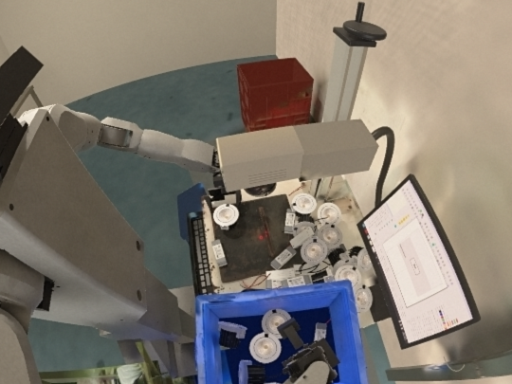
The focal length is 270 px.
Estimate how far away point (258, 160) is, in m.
0.575
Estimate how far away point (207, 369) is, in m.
0.558
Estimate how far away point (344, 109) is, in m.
0.660
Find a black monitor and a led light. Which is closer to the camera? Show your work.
Black monitor: pixel (444, 307), depth ≈ 55.8 cm
Led light: pixel (327, 210), depth ≈ 94.4 cm
Compare the depths: 55.8 < 94.4
Closer: black monitor
